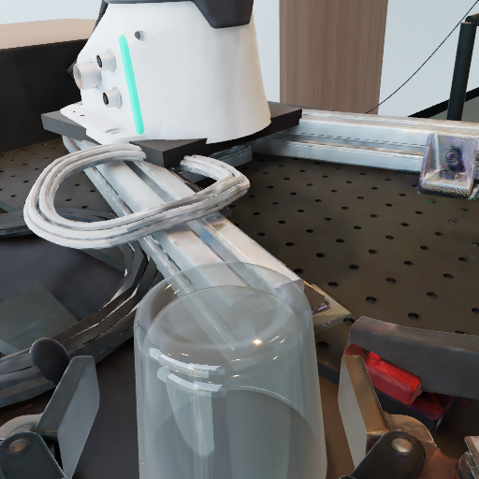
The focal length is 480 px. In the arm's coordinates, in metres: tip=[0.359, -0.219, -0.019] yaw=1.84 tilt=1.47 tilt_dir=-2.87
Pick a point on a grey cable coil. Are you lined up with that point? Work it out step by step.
Grey cable coil: pixel (45, 195)
Going straight down, the gripper lands at: (226, 445)
Error right in the picture ≈ -0.121 m
Error up in the picture ≈ 0.157 m
Picture right, in the arm's axes = (cos(yaw), sin(yaw)) = (cos(1.84), sin(1.84)) = (-0.266, 0.964)
Picture up, in the arm's axes = (-sin(yaw), cos(yaw)) = (-0.964, -0.266)
Move = error right × picture right + error up × picture up = -0.121 × (-0.266, 0.964) + 0.157 × (-0.964, -0.266) = (-0.119, -0.158) m
New position = tip + move = (0.359, -0.219) + (-0.119, -0.158) = (0.240, -0.377) m
Distance to move = √((-0.119)² + (-0.158)²) = 0.198 m
Lined up (within 0.02 m)? 0.198 ≥ 0.02, so no
